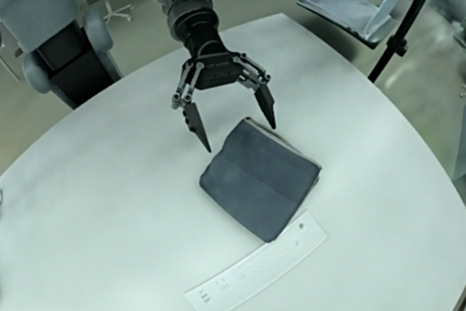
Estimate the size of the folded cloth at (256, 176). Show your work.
Real span ≈ 17.2 cm
Edges: (220, 150), (298, 208)
Apparent span = √((298 - 220)² + (208 - 150)²) = 97 px
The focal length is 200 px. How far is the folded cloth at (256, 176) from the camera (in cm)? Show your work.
Depth = focal length · real span / apparent span = 200 · 17.2 / 97 = 35.5 cm
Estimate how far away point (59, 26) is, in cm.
28.4
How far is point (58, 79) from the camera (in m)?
0.38
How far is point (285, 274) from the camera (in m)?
0.32
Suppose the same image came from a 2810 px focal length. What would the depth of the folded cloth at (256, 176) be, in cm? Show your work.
Depth = focal length · real span / apparent span = 2810 · 17.2 / 97 = 498.3 cm
